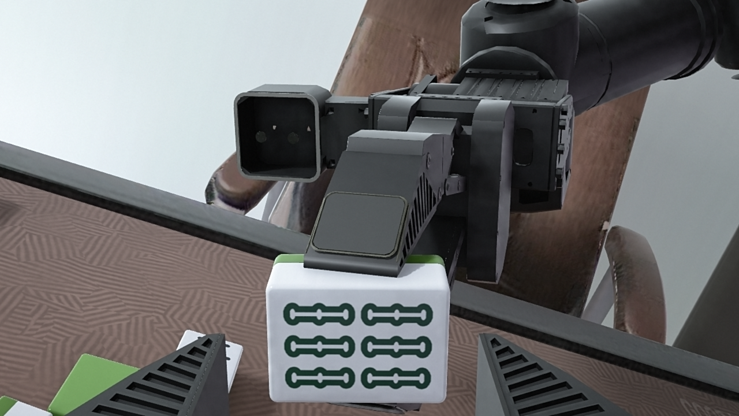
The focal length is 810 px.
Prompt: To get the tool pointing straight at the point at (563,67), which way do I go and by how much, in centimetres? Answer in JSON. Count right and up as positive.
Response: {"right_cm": 12.7, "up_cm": 3.7}

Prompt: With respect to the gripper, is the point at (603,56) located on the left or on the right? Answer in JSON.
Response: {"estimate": "right"}

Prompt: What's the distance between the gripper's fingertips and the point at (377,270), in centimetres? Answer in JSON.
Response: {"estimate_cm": 3.1}

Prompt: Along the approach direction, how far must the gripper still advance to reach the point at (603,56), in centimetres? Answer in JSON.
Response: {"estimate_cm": 36.1}

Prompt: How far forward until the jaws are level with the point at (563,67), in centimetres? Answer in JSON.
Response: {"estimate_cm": 32.8}

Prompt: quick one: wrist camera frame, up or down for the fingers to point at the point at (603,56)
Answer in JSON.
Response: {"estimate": "up"}

